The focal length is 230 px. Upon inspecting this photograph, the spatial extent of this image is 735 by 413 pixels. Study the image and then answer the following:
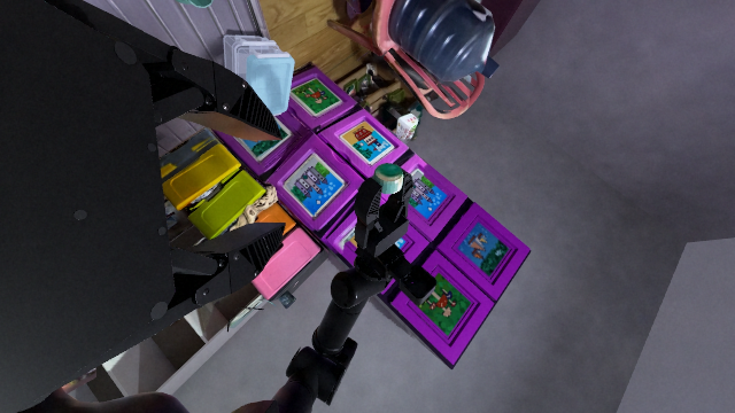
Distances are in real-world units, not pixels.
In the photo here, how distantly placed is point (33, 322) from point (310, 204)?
1.073 meters

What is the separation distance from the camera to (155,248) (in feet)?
0.221

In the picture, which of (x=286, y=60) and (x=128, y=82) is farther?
(x=286, y=60)

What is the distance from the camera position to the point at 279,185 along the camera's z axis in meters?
1.112

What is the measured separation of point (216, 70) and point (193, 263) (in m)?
0.086

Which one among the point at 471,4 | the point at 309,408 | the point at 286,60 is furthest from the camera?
the point at 471,4

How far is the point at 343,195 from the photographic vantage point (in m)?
1.079

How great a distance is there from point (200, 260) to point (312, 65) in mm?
1568

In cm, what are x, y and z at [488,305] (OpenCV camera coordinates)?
(54.7, 44.9, 104.0)

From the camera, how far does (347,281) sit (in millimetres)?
479

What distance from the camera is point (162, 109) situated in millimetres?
81

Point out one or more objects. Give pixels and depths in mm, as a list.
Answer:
- green drawer (229,202): 1022 mm
- water jug (442,25): 873 mm
- purple panel (440,321): 1014 mm

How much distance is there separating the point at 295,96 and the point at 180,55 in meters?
1.337

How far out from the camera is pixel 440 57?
933mm

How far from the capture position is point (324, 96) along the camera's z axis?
1.311 meters

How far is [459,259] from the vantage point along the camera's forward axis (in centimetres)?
109.1

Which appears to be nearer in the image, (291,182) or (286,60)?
(286,60)

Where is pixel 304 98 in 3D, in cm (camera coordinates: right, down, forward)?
(-34.7, -60.2, 127.6)
